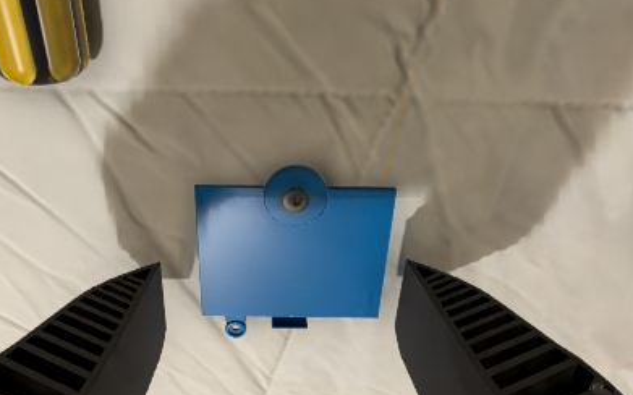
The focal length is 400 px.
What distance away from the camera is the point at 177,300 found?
13.0cm

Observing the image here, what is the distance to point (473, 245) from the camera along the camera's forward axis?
129mm

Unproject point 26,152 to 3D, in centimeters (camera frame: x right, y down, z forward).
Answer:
(-7.7, -1.2, 9.4)

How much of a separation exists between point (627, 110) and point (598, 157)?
0.044 feet

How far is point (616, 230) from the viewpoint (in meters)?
0.13

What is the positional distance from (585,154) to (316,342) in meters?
0.10

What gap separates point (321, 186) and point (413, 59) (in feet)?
0.13

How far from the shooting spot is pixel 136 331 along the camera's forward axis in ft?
0.29

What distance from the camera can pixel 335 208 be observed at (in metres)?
0.11

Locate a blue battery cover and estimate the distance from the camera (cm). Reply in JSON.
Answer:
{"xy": [314, 271], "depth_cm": 12.1}

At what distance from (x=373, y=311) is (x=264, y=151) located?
63mm

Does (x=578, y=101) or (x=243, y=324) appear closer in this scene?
(x=578, y=101)

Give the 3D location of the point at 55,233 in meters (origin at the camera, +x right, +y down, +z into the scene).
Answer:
(-0.079, 0.010, 0.110)

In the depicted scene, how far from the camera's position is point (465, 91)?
100 millimetres

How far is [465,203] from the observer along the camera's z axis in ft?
0.39

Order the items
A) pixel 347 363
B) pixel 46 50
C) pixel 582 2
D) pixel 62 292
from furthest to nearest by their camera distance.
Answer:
pixel 347 363, pixel 62 292, pixel 582 2, pixel 46 50

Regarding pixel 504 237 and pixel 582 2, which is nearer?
pixel 582 2

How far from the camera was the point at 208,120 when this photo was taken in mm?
95
